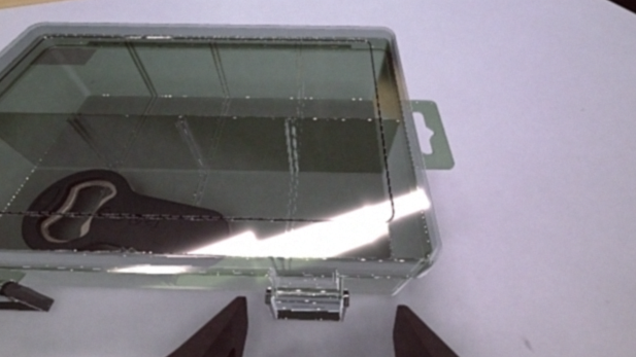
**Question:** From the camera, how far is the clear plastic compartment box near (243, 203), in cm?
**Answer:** About 10.0 centimeters.

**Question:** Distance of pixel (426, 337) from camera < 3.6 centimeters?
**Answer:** No.

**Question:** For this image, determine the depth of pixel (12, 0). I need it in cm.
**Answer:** About 33.0 centimeters.

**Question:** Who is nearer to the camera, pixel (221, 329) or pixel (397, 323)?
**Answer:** Pixel (221, 329).

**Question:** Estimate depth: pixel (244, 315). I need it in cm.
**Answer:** About 9.9 centimeters.

